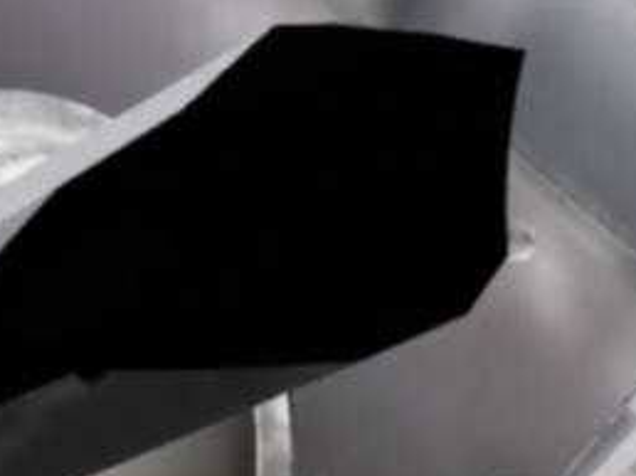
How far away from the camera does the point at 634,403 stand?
0.243 m

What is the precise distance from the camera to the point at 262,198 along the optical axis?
2.0 cm

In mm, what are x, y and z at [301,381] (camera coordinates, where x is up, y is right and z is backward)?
(-2, 0, -18)

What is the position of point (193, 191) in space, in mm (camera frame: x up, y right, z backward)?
(1, -2, -20)

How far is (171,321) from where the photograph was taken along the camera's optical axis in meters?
0.021

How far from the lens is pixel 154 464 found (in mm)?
281

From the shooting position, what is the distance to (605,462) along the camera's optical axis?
0.246 metres

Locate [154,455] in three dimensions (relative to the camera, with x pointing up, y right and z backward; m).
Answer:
(-0.043, -0.032, -0.281)

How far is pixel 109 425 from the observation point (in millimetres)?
19

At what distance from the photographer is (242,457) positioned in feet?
0.887

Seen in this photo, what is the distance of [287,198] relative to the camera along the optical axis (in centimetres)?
2.0

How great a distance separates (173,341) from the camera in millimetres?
21
